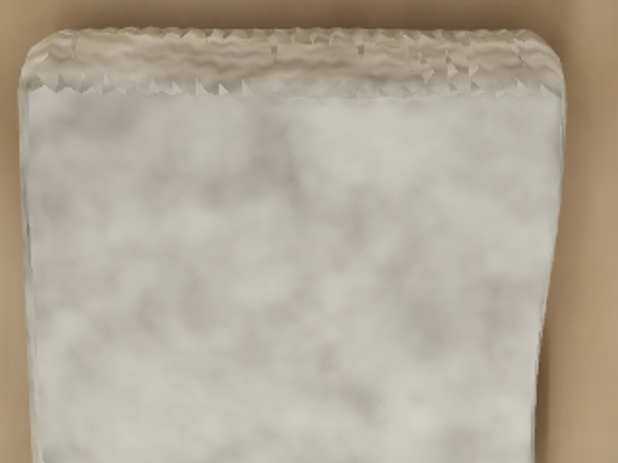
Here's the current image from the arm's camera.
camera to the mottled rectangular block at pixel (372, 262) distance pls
191 mm
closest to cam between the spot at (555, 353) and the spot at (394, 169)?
The spot at (394, 169)
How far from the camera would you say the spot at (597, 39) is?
211 mm
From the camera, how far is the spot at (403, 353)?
195 mm
